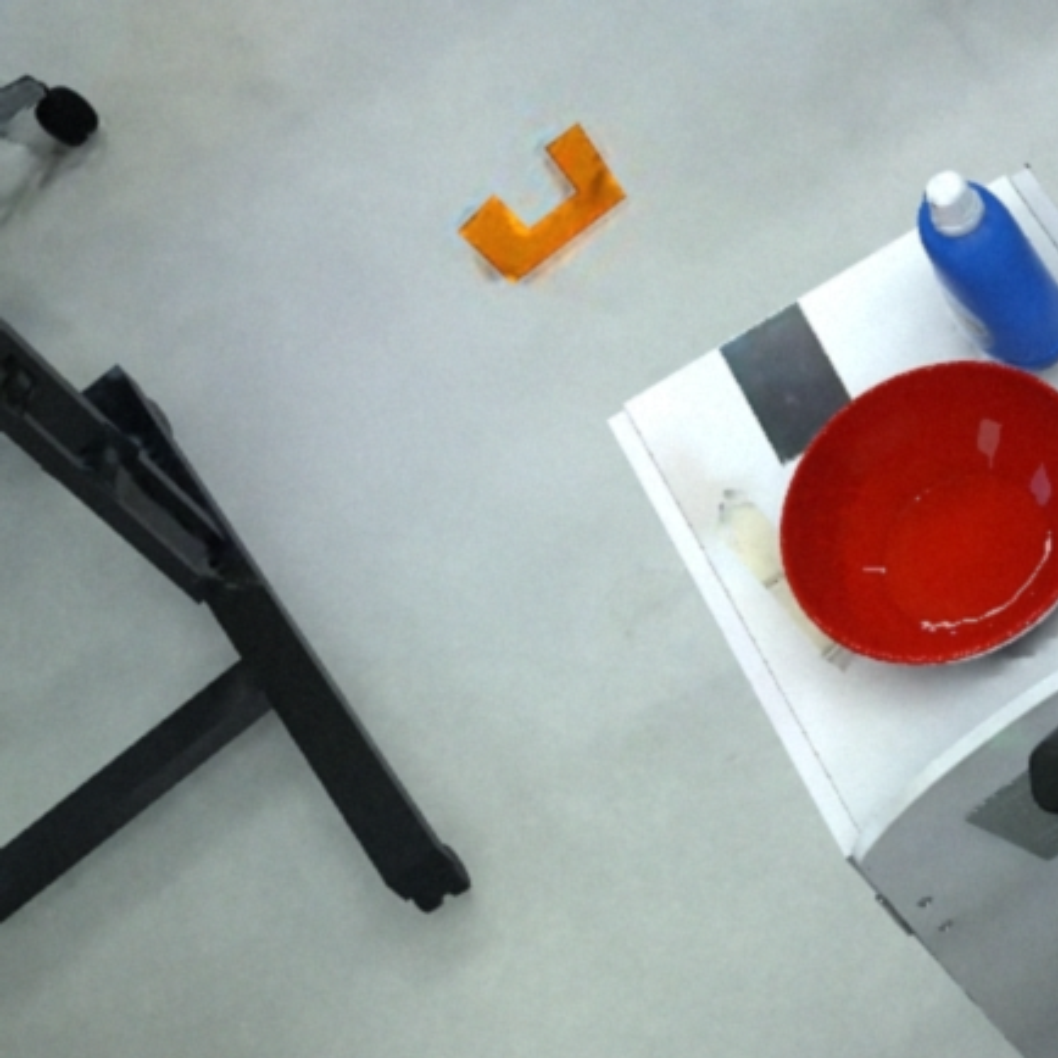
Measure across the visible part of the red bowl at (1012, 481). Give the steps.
Real span ≈ 14.9 cm
Edges: (942, 363), (942, 662)
Span in pixels = 662 - 363 = 299 px
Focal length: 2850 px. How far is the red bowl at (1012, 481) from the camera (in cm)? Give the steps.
Distance from the camera = focal length * real span / span in pixels = 2850 * 14.9 / 299 = 142.0 cm
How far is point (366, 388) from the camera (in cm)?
263.6
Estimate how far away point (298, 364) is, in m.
2.677
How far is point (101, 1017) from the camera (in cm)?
242.3
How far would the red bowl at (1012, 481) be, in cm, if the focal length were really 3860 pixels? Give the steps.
Distance from the camera = focal length * real span / span in pixels = 3860 * 14.9 / 299 = 192.4 cm
